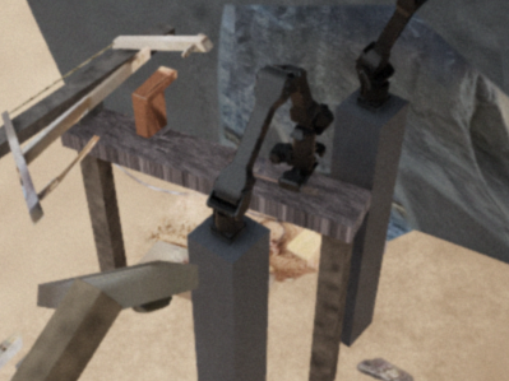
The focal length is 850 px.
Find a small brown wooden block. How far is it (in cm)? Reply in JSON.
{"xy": [144, 117], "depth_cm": 243.7}
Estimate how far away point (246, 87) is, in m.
3.016
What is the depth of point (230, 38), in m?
2.846
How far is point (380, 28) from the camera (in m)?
2.436
